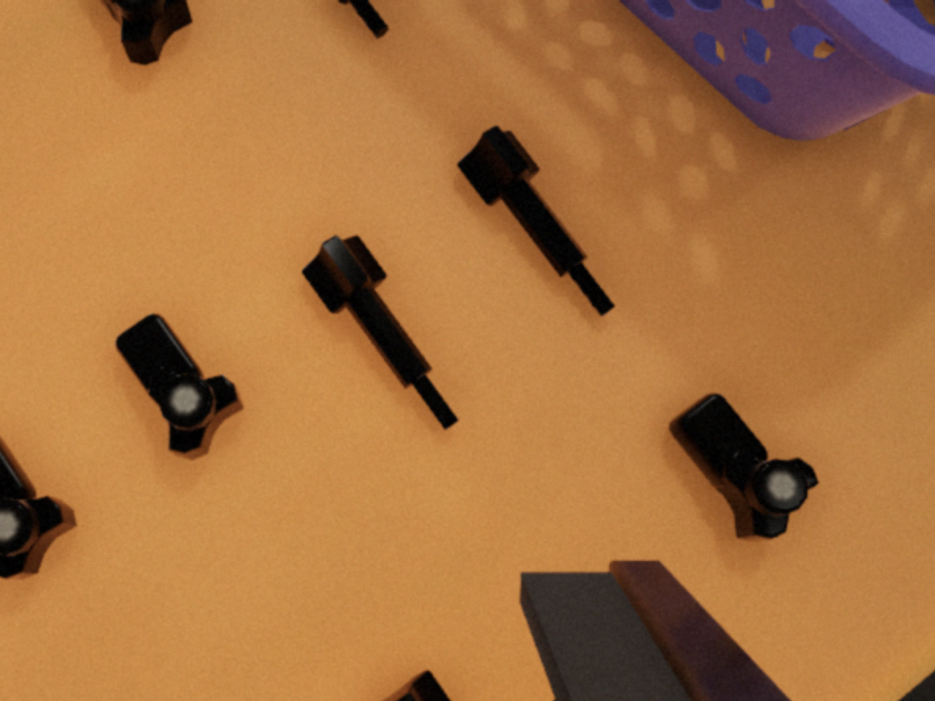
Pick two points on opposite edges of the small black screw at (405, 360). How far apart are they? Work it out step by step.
True size ≈ 4.6 cm
Endpoints: (322, 243), (452, 425)
Size in pixels = sqrt((452 - 322)^2 + (425 - 243)^2) = 224 px
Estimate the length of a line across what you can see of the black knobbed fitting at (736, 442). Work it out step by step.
True size ≈ 2.9 cm
Endpoints: (706, 394), (787, 522)
Size in pixels = sqrt((787 - 706)^2 + (522 - 394)^2) = 151 px
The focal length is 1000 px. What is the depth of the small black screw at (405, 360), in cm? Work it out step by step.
Depth = focal length * true size / size in pixels = 1000 * 4.6 / 224 = 20.5 cm
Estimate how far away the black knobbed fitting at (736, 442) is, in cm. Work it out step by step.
Depth = focal length * true size / size in pixels = 1000 * 2.9 / 151 = 19.2 cm
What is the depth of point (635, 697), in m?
0.063
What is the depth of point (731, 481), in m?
0.199
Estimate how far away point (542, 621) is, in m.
0.074
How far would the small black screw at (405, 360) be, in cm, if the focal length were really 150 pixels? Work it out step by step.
Depth = focal length * true size / size in pixels = 150 * 4.6 / 224 = 3.1 cm
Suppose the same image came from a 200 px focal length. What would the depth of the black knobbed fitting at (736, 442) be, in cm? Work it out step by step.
Depth = focal length * true size / size in pixels = 200 * 2.9 / 151 = 3.8 cm
